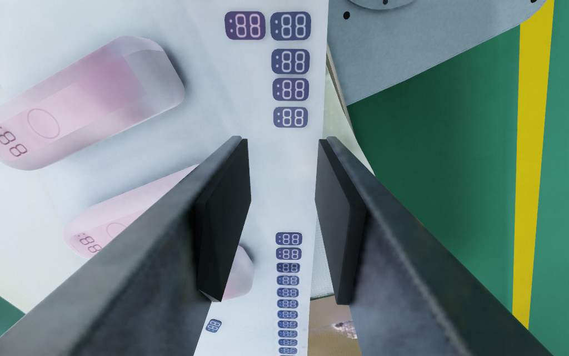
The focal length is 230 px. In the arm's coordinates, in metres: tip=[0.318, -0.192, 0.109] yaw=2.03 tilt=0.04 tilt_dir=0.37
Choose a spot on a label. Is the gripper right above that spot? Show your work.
Label: at (280, 63)
Going straight down, the gripper lands at: (285, 145)
Offset right in the image: about -0.002 m
Offset up in the image: about 0.041 m
Image right, in the arm's axes = (cos(yaw), sin(yaw)) = (cos(2.03), sin(2.03)) = (-0.443, 0.896)
Image up, in the arm's axes = (-sin(yaw), cos(yaw)) = (-0.896, -0.443)
Move = offset right * image right + offset up * image up = -0.002 * (-0.443, 0.896) + 0.041 * (-0.896, -0.443) = (-0.036, -0.020) m
Target = tip + move = (0.318, -0.192) + (-0.036, -0.020) = (0.282, -0.212) m
Distance to move = sqrt((-0.036)^2 + (-0.020)^2) = 0.041 m
Lined up (within 0.02 m)? 0.041 >= 0.02, so no
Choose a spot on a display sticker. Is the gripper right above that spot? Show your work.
Display sticker: at (293, 21)
Going straight down, the gripper lands at: (285, 145)
Offset right in the image: about 0.004 m
Offset up in the image: about 0.057 m
Image right, in the arm's axes = (cos(yaw), sin(yaw)) = (cos(2.03), sin(2.03)) = (-0.443, 0.896)
Image up, in the arm's axes = (-sin(yaw), cos(yaw)) = (-0.896, -0.443)
Move = offset right * image right + offset up * image up = 0.004 * (-0.443, 0.896) + 0.057 * (-0.896, -0.443) = (-0.053, -0.022) m
Target = tip + move = (0.318, -0.192) + (-0.053, -0.022) = (0.265, -0.214) m
Distance to move = sqrt((-0.053)^2 + (-0.022)^2) = 0.057 m
Lined up (within 0.02 m)? 0.057 >= 0.02, so no
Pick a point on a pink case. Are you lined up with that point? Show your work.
Pink case: at (33, 132)
Going straight down, the gripper lands at: (285, 145)
Offset right in the image: about -0.111 m
Offset up in the image: about 0.013 m
Image right, in the arm's axes = (cos(yaw), sin(yaw)) = (cos(2.03), sin(2.03)) = (-0.443, 0.896)
Image up, in the arm's axes = (-sin(yaw), cos(yaw)) = (-0.896, -0.443)
Move = offset right * image right + offset up * image up = -0.111 * (-0.443, 0.896) + 0.013 * (-0.896, -0.443) = (0.038, -0.105) m
Target = tip + move = (0.318, -0.192) + (0.038, -0.105) = (0.356, -0.297) m
Distance to move = sqrt(0.038^2 + (-0.105)^2) = 0.112 m
Lined up (within 0.02 m)? 0.112 >= 0.02, so no
